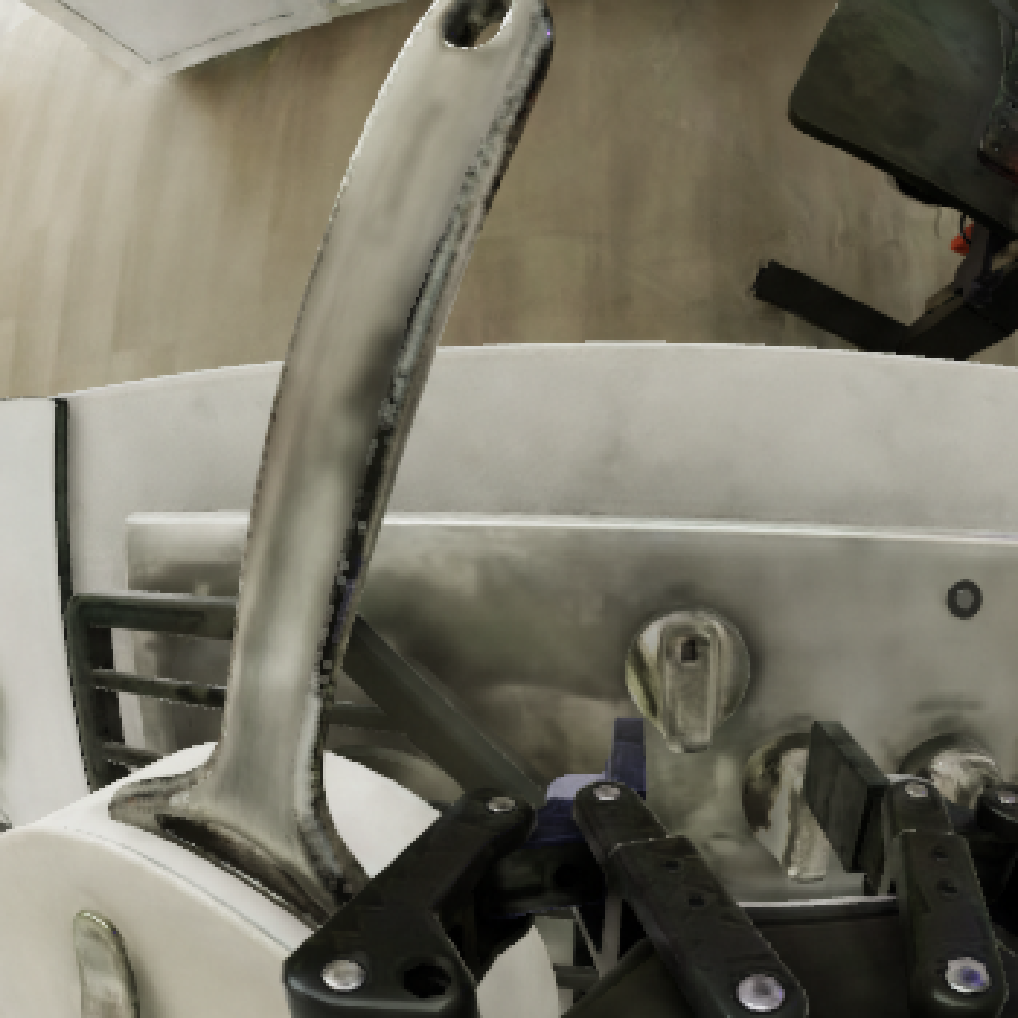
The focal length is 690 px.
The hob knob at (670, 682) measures 43 millimeters across.
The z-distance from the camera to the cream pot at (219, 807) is 130 millimeters.
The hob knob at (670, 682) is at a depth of 212 millimeters.
